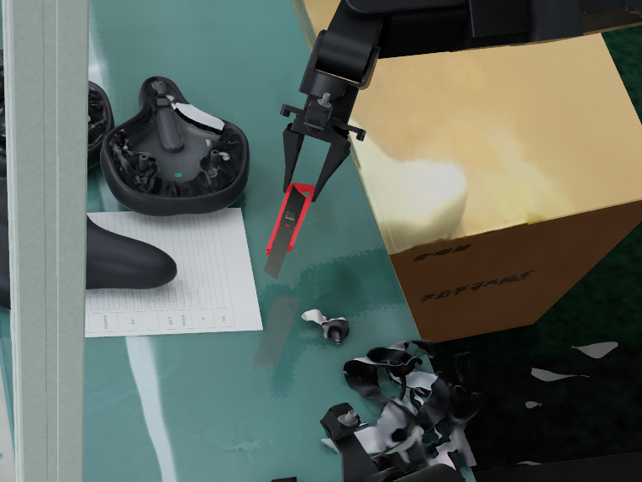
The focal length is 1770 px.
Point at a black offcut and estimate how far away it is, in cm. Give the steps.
Pixel: (447, 403)
Edge pixels: (434, 382), (476, 412)
Size in pixels = sqrt((476 - 434)^2 + (412 - 382)^2) = 52 px
True size: about 6.2 cm
Distance from the camera = focal length * true size / size in pixels = 1770 * 6.2 / 52 = 211.0 cm
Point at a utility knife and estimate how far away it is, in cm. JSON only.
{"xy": [286, 231], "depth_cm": 209.1}
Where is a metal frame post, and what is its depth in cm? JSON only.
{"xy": [40, 435], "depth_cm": 110.7}
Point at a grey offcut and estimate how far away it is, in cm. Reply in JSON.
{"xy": [448, 451], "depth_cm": 198.8}
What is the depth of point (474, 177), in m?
2.596
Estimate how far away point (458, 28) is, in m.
2.185
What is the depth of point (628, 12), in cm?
199.0
